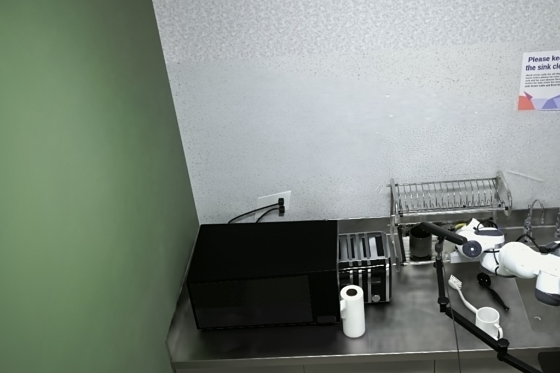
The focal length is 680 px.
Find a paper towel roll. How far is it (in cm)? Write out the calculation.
Location: (357, 325)
Endpoints: (351, 285), (353, 337)
Size in pixels = √((353 − 351)² + (337 − 285)²) = 52 px
Real size ≈ 20.8 cm
Depth = focal length × real size ÷ size in pixels = 680 × 20.8 ÷ 52 = 272.0 cm
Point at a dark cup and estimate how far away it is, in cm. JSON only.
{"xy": [416, 247], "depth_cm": 291.6}
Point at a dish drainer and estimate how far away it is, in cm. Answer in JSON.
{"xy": [404, 243], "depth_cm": 302.7}
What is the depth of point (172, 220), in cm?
272.4
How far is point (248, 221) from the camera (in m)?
3.153
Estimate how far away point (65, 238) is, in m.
1.747
